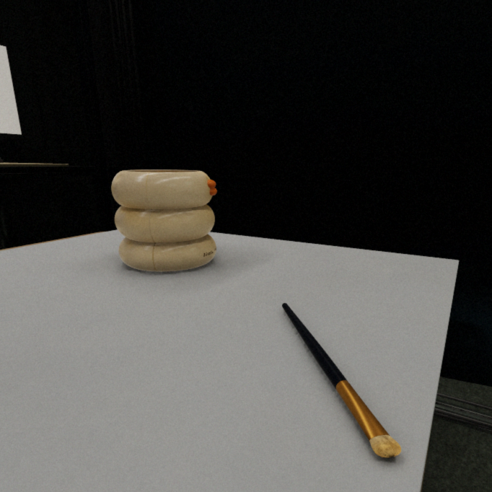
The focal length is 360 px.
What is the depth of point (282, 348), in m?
0.22
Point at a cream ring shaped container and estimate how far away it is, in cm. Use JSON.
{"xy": [171, 235], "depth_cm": 35.2}
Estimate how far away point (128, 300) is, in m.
0.29
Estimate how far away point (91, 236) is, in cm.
53.7
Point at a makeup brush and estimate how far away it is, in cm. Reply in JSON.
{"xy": [325, 362], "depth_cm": 19.2}
